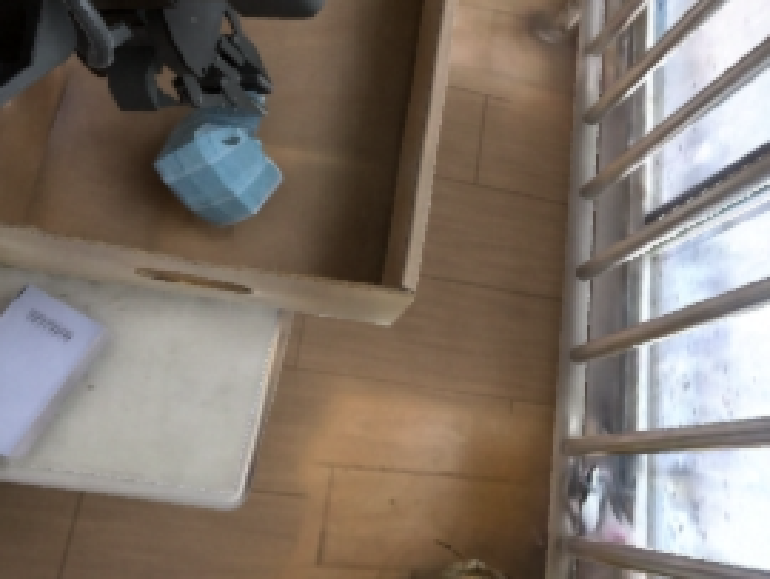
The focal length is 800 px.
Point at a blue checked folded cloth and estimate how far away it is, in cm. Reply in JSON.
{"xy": [235, 189], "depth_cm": 53.8}
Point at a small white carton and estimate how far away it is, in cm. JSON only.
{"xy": [32, 355], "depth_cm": 49.3}
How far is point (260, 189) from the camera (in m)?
0.556
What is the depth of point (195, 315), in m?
0.559
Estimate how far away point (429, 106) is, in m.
0.542
